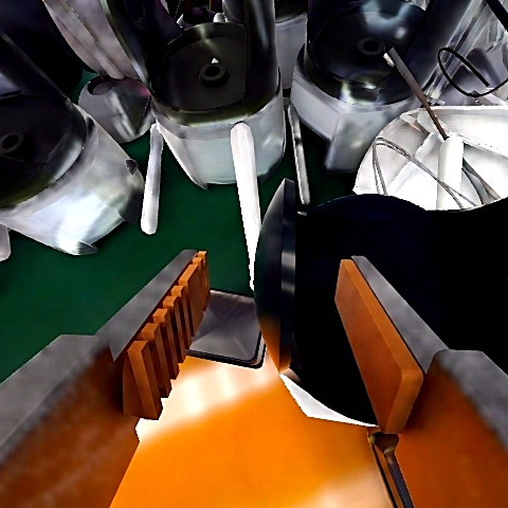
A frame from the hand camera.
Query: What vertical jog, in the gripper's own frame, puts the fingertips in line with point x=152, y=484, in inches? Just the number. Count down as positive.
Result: 6.5
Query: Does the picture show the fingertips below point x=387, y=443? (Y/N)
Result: N.
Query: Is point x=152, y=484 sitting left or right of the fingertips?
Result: left
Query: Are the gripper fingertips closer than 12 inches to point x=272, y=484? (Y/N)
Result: Y.
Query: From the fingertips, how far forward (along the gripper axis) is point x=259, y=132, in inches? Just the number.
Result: 5.9
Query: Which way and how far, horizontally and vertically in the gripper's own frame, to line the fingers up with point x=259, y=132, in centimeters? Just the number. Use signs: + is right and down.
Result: (-1.3, -4.3)
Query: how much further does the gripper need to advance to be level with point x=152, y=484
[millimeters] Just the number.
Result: 18
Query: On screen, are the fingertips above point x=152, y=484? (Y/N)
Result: Y.
